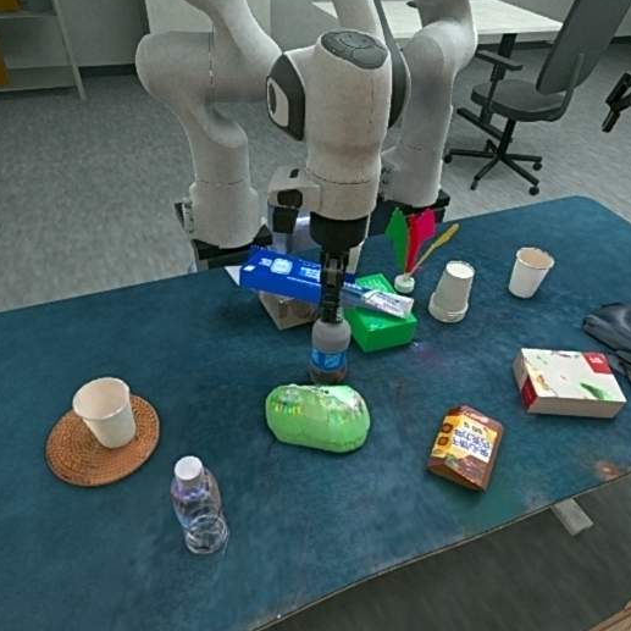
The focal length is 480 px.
The depth at pixel (435, 72) is 968 millimeters.
The z-distance from the camera to pixel (104, 408) is 710 millimeters.
Between the blue toothpaste box at (256, 274) and the white paper cup at (114, 425), the one lying at greater depth is the blue toothpaste box.
Of the green snack packet at (343, 407) and pixel (117, 238), the more distant from the viewpoint is pixel (117, 238).
A string stretched from the white paper cup at (114, 425) to the green snack packet at (343, 407) would measure 326 millimeters.
